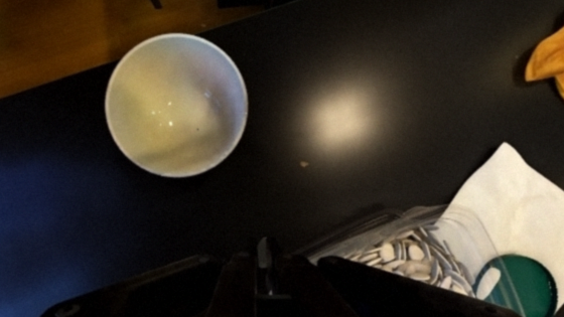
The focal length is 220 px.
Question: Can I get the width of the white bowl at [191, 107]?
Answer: Approx. 11.4 cm.

